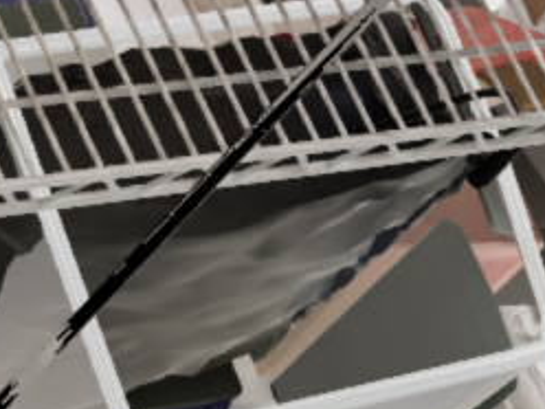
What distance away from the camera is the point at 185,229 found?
2.17 metres

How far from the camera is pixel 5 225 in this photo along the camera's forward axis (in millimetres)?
2133

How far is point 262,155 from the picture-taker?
2.06m

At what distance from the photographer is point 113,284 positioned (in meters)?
1.59

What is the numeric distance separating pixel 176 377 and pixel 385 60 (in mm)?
346

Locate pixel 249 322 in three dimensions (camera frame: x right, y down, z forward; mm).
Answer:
(-14, 69, 2387)

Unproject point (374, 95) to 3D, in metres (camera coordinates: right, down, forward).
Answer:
(0.058, -0.062, 2.297)

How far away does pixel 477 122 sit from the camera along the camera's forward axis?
2.15 m

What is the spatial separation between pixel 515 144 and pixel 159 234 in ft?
2.17

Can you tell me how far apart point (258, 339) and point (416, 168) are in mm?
235

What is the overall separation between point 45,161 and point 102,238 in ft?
0.17

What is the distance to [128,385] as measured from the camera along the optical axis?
2372 mm

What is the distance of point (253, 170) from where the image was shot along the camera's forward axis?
6.788 feet

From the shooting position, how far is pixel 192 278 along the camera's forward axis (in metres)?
2.24

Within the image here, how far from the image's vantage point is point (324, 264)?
2.35 meters

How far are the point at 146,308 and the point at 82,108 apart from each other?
0.13 m

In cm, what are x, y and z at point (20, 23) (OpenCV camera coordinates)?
(-15.8, -11.4, 254.3)
